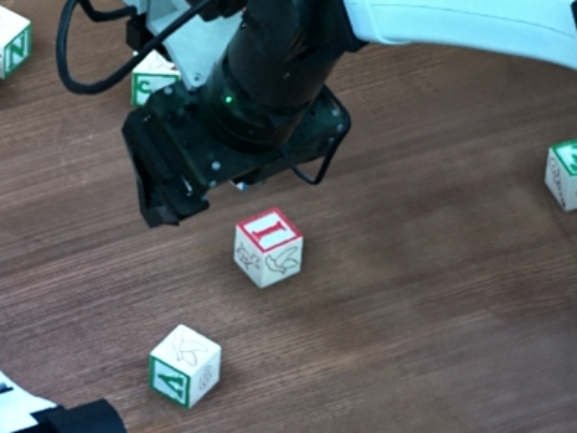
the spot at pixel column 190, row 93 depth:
209 centimeters
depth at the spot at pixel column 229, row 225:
228 centimeters
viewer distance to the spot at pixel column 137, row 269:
225 centimeters
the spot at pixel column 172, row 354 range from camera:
216 centimeters
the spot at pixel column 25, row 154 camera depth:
231 centimeters
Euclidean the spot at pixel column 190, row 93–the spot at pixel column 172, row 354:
16 centimeters
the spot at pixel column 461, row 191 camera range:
231 centimeters
